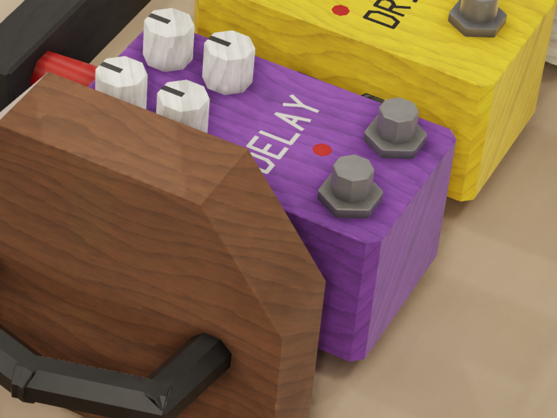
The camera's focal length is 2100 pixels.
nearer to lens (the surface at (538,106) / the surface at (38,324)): surface at (38,324)
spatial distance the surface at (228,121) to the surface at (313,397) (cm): 8
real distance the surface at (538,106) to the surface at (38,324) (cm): 20
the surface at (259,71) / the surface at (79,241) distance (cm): 10
